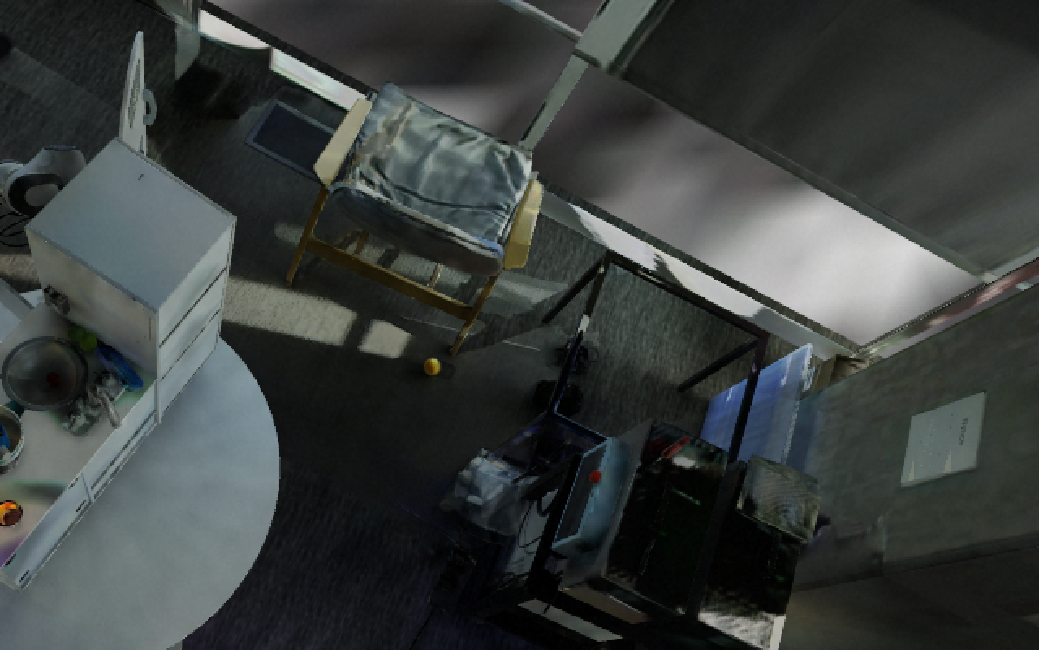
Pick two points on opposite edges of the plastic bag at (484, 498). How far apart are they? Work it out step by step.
Physical span ≈ 26.5 cm
Edge pixels: (472, 535), (496, 465)
Span in pixels = √((496 − 472)² + (535 − 465)²) = 74 px
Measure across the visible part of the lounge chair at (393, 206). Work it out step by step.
Physical span ≈ 75.1 cm
Edge pixels: (313, 172), (524, 263)
Span in pixels = √((524 − 313)² + (263 − 172)²) = 230 px
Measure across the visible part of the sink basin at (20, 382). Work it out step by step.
Physical span ≈ 16.4 cm
Edge pixels: (43, 336), (43, 411)
Span in pixels = 411 − 336 = 75 px
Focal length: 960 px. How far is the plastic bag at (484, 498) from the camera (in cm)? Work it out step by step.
Depth = focal length × physical span ÷ span in pixels = 960 × 26.5 ÷ 74 = 343.8 cm
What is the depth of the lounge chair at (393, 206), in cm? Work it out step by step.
Depth = focal length × physical span ÷ span in pixels = 960 × 75.1 ÷ 230 = 313.5 cm
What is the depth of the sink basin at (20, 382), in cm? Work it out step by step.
Depth = focal length × physical span ÷ span in pixels = 960 × 16.4 ÷ 75 = 209.9 cm
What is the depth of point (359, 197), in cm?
269.1
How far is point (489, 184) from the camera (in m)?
3.497
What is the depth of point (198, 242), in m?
1.865
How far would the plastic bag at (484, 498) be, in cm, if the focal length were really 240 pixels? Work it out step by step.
Depth = focal length × physical span ÷ span in pixels = 240 × 26.5 ÷ 74 = 85.9 cm
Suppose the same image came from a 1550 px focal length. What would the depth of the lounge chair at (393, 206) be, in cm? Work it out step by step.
Depth = focal length × physical span ÷ span in pixels = 1550 × 75.1 ÷ 230 = 506.1 cm
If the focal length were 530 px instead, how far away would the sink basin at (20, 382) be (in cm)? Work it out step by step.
Depth = focal length × physical span ÷ span in pixels = 530 × 16.4 ÷ 75 = 115.9 cm
